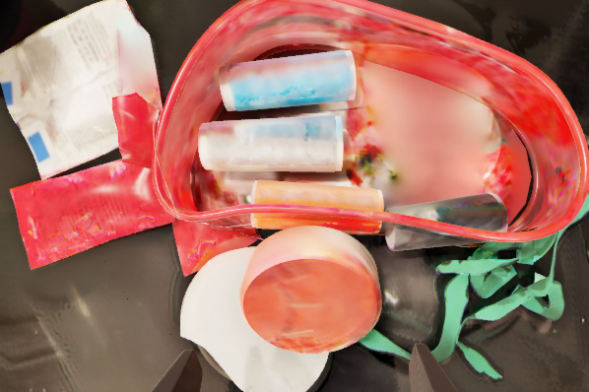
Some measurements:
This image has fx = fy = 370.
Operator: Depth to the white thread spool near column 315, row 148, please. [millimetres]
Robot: approximately 140 mm
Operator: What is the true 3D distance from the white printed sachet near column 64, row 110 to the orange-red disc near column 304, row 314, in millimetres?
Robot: approximately 143 mm
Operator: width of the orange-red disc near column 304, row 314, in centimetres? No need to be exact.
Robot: approximately 5 cm
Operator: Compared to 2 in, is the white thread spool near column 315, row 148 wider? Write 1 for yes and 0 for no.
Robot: 0
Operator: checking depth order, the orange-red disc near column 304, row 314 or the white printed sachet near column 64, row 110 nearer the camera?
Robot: the orange-red disc
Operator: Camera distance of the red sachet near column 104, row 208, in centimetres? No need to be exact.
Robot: approximately 16 cm
